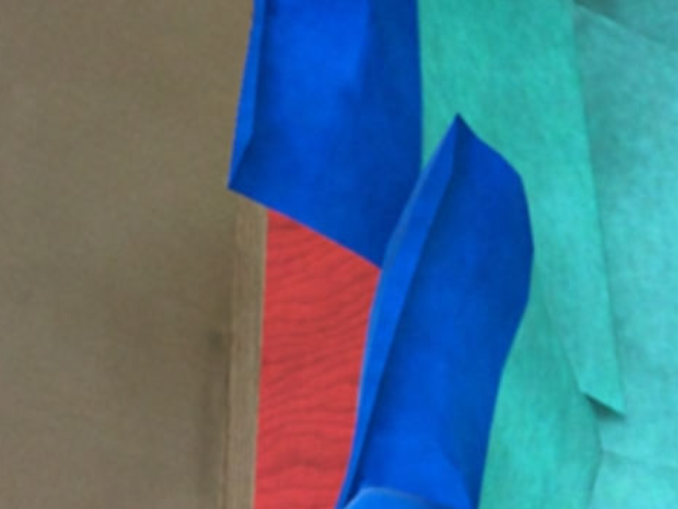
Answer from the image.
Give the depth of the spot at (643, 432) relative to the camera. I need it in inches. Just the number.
7.3
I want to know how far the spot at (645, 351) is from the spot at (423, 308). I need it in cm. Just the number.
8.2
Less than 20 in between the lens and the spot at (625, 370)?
yep
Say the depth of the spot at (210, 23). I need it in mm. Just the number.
614
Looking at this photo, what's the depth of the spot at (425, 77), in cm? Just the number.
15.8
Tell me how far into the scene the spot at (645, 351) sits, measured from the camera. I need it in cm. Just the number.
19.2
